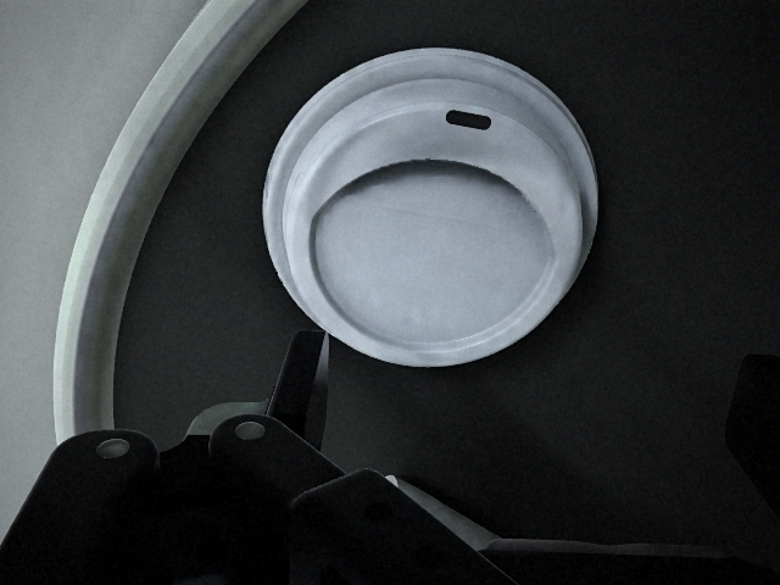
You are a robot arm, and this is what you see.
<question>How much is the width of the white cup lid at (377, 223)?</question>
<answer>8.3 cm</answer>
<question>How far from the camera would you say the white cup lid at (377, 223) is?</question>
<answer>19.0 cm</answer>
